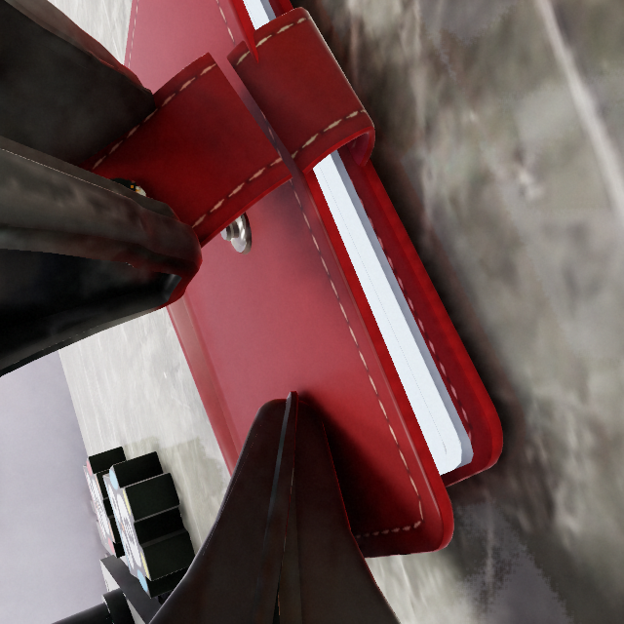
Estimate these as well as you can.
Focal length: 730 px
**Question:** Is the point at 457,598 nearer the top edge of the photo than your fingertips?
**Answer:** no

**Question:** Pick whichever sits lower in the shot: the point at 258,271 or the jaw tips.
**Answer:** the jaw tips

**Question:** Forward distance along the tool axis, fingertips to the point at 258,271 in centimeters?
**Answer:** 1.4cm

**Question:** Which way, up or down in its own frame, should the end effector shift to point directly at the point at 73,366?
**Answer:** down

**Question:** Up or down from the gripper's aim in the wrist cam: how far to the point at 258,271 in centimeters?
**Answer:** 3.1cm up

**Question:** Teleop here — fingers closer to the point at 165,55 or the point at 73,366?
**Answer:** the point at 165,55

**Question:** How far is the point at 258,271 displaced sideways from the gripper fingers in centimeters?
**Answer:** 0.4cm to the left

